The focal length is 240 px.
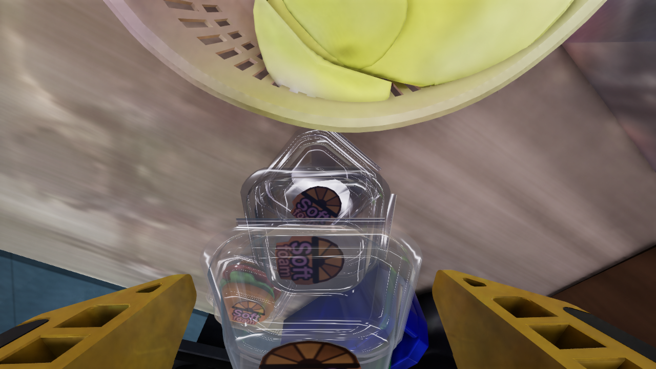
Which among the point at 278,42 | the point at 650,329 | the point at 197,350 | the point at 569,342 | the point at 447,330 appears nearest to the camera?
the point at 569,342

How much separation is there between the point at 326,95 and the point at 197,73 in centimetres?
5.6

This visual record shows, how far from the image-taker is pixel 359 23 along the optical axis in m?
0.112

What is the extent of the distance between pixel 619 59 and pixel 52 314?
274mm

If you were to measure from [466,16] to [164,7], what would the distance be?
0.124m

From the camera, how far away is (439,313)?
0.093 meters

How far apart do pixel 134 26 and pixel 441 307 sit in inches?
6.03

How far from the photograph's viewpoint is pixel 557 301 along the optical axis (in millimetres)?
70

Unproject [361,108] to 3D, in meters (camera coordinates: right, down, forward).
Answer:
(0.015, -0.035, 0.110)

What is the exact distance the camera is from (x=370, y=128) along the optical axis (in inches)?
4.20

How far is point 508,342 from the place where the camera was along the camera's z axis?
61mm

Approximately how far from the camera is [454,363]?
259 millimetres

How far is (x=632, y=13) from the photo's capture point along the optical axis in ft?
0.424

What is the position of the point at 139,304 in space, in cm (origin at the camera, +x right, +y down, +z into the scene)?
(-5.4, 3.4, 6.9)

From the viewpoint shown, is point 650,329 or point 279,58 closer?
point 279,58

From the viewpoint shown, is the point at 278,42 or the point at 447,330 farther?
the point at 278,42

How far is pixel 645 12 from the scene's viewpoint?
4.88 inches

